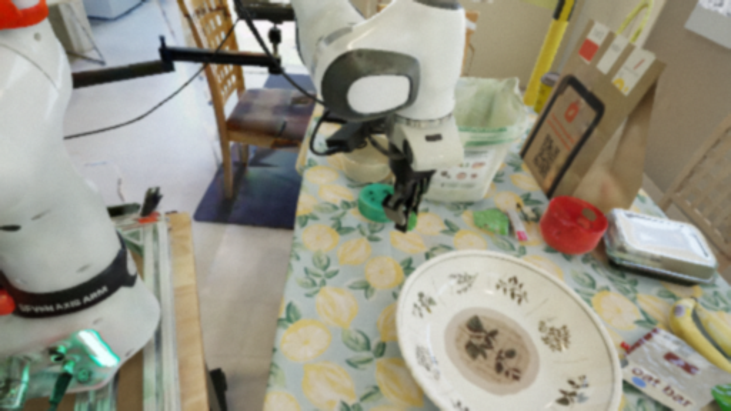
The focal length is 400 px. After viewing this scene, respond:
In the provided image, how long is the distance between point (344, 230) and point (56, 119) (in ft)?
1.831

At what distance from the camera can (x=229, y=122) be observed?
5.647 feet

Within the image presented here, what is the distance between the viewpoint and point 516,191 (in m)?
1.007

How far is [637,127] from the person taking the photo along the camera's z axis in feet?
2.640

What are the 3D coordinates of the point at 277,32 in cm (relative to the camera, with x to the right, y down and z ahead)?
(-18.5, -36.6, 84.6)

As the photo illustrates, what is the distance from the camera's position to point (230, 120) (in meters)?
1.722

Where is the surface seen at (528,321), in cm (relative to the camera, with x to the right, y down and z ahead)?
(28.1, 20.0, 68.9)

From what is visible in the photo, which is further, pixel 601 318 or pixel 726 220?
pixel 726 220

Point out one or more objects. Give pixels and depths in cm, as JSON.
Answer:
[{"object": "clear lidded food container", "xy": [668, 243], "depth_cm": 80.3}, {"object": "oat bar packet", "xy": [687, 383], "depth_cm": 62.9}, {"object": "bananas", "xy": [716, 330], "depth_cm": 70.4}, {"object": "chair", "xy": [294, 110], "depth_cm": 181.2}, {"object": "red hollow cylinder", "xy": [563, 219], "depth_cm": 91.3}]

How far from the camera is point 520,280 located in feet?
2.354

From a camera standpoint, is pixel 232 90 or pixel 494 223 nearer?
pixel 494 223

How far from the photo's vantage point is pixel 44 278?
0.413m

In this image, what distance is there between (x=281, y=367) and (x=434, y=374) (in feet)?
0.746

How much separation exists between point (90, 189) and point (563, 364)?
68.3 cm

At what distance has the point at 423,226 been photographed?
87.3 centimetres

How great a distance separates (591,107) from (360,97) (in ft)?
2.221

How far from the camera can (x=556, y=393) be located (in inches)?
23.37

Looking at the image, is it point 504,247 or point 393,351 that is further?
point 504,247
